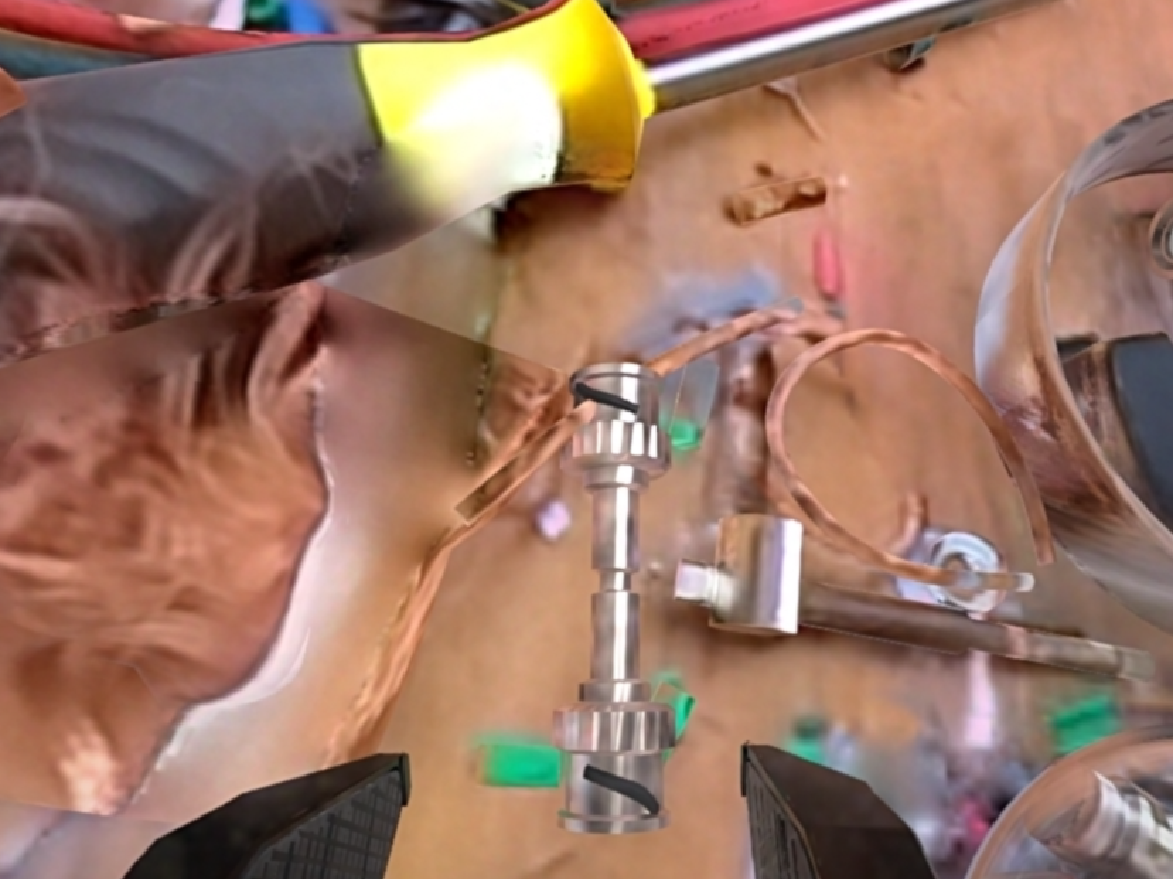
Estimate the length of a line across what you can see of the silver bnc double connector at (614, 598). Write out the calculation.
Physical span ~ 5.4 cm
Endpoints: (614, 364), (614, 833)
Span in pixels = 833 - 364 = 469 px
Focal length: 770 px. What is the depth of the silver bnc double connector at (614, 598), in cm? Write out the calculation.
Distance from the camera = focal length * physical span / span in pixels = 770 * 5.4 / 469 = 8.9 cm
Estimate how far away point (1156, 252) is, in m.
0.125
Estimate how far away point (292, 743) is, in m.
0.085
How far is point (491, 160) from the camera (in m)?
0.105
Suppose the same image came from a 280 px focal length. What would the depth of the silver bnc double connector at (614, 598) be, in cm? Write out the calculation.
Distance from the camera = focal length * physical span / span in pixels = 280 * 5.4 / 469 = 3.2 cm
